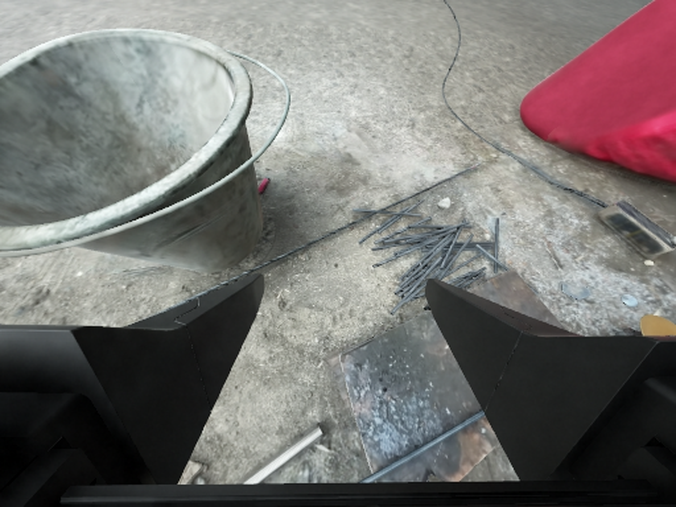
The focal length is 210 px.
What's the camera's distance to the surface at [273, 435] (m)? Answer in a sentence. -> The camera is 0.287 metres from the surface at [273, 435].
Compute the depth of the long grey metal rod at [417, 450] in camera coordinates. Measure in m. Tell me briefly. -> 0.233 metres.
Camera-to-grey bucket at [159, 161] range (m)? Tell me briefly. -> Around 0.375 metres.
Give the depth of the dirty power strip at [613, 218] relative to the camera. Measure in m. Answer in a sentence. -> That's 0.460 metres.
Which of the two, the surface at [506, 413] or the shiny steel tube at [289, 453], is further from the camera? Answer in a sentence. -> It would be the shiny steel tube at [289, 453].
